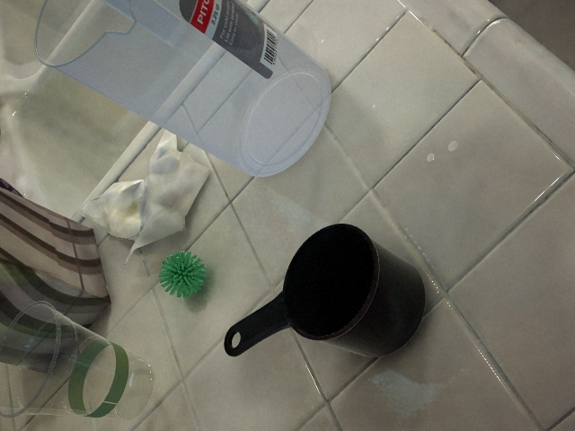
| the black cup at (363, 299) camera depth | 544 mm |
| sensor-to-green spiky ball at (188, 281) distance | 655 mm |
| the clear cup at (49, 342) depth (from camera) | 665 mm |
